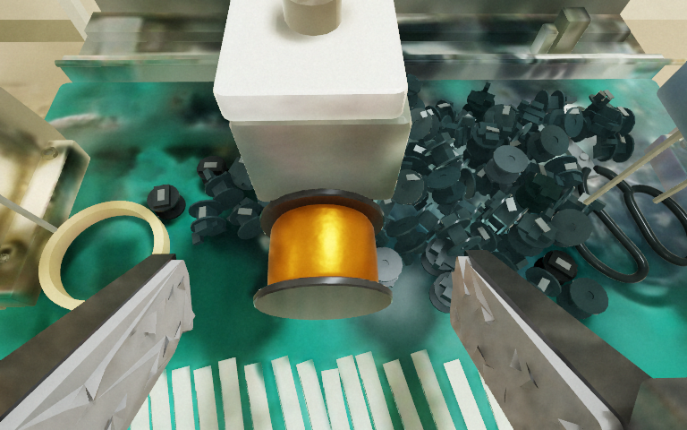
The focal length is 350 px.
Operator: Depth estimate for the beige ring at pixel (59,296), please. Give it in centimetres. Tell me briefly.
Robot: From the lens, the beige ring at pixel (59,296) is about 28.9 cm away.
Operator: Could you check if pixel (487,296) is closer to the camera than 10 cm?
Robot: yes
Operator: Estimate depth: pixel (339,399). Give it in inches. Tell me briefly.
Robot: The camera sees pixel (339,399) at a depth of 10.7 in.
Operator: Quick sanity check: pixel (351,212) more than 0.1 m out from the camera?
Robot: no
